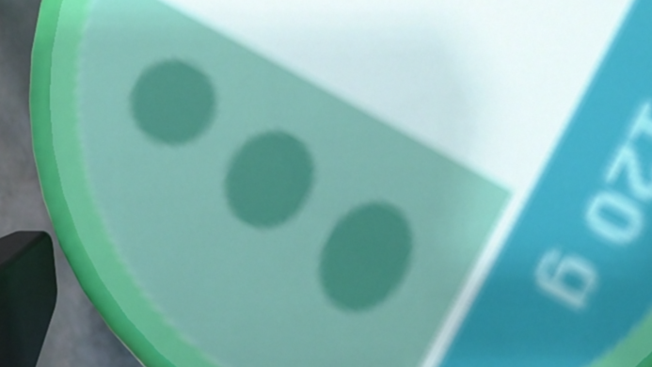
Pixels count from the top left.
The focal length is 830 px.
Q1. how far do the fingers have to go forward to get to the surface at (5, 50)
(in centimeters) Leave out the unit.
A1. 4.1

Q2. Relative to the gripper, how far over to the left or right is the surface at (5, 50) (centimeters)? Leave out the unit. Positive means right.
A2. -6.3

